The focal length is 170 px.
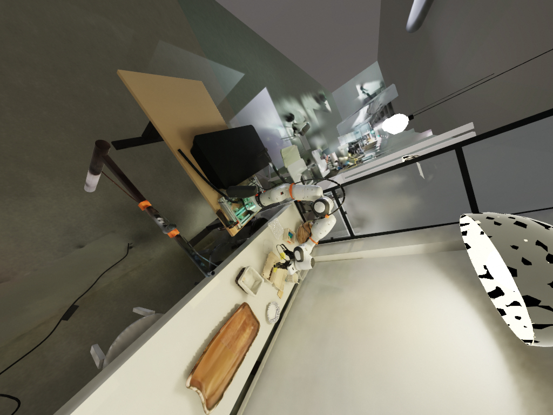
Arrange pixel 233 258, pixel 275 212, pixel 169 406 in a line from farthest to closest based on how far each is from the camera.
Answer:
1. pixel 275 212
2. pixel 233 258
3. pixel 169 406

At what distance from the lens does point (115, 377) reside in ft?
2.147

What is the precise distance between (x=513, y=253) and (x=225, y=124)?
1.826m

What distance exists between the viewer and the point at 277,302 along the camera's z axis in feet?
4.511

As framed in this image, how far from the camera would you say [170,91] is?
1180 millimetres

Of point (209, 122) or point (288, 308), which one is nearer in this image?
point (209, 122)

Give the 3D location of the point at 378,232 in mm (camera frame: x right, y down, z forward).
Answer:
(1083, 267, 1757)

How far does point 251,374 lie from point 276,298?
53.1 cm

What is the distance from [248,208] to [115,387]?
1.089m

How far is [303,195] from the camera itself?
3.673ft

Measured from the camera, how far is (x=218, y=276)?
3.583 ft

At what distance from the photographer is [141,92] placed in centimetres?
102.3

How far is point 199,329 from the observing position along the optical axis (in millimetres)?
923

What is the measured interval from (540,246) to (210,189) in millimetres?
1514

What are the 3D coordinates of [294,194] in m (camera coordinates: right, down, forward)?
(0.126, -0.088, 1.151)

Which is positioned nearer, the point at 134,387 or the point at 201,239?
the point at 134,387

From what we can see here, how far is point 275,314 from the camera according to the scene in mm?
1363
